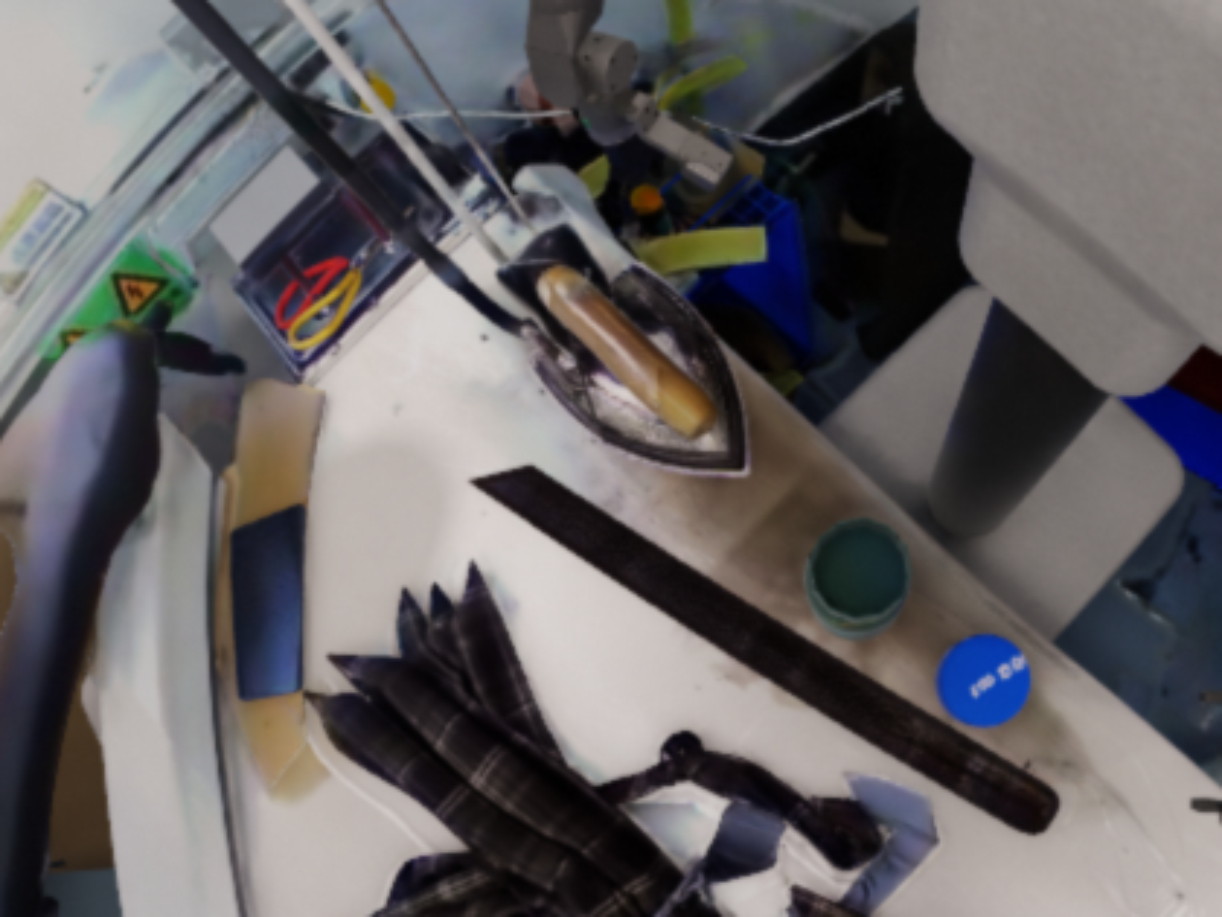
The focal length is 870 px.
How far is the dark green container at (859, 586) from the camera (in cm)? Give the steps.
Actual size ≈ 7.3 cm
Opposite edges: (803, 579), (910, 579)
Size in pixels = 910 - 803 = 107 px
Depth = focal length * actual size / size in pixels = 870 * 7.3 / 107 = 59.4 cm
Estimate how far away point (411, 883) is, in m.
0.667
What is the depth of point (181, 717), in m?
0.702
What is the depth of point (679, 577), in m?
0.717
